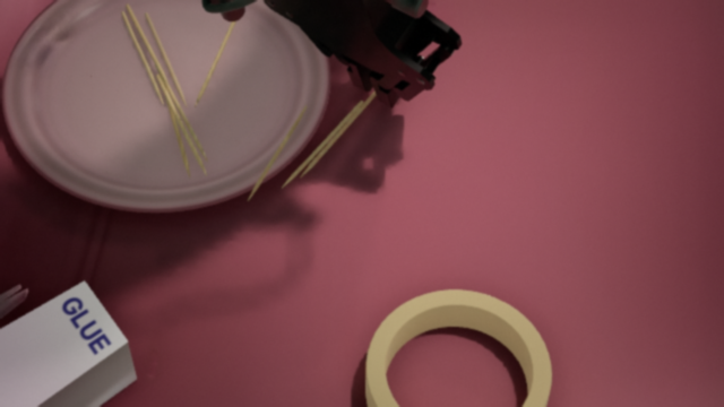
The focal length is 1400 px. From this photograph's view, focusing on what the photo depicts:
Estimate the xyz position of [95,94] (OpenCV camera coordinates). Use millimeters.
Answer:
(-128, -53, 674)

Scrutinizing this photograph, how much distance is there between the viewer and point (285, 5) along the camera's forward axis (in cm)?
61.7

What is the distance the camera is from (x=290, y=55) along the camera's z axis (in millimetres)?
687

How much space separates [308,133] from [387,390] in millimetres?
144

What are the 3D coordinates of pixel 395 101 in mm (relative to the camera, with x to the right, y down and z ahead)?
(16, -49, 667)

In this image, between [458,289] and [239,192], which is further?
[239,192]

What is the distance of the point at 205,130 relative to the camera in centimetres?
66.2

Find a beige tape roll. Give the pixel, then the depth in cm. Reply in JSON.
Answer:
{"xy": [416, 310], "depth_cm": 58.7}

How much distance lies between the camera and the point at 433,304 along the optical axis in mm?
589

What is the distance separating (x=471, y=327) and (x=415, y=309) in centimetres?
3.0

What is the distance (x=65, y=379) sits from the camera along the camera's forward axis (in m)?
0.551

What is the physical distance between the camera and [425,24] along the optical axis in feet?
1.979

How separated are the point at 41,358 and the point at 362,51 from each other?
189 mm

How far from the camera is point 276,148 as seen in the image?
0.649 m

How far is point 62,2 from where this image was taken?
700 mm

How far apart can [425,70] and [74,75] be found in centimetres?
18.9

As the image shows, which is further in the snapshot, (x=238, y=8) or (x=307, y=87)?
(x=307, y=87)

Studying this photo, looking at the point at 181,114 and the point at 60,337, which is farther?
the point at 181,114
